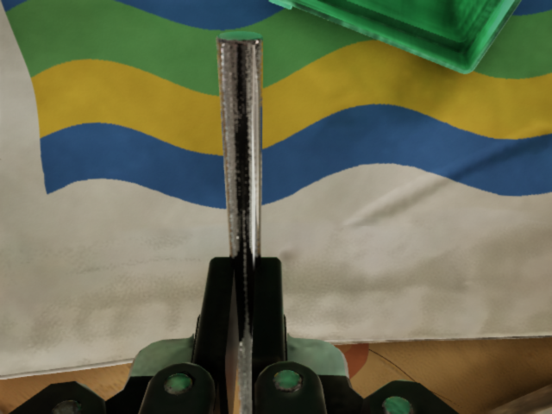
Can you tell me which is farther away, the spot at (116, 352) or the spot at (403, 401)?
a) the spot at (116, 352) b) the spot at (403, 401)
a) the spot at (116, 352)
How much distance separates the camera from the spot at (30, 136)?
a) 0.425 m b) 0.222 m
b) 0.222 m
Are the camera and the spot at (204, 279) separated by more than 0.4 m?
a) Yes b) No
b) No
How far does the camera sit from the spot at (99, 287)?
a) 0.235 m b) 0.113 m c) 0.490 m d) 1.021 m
a) 0.235 m
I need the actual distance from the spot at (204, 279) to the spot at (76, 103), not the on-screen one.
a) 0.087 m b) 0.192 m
a) 0.087 m
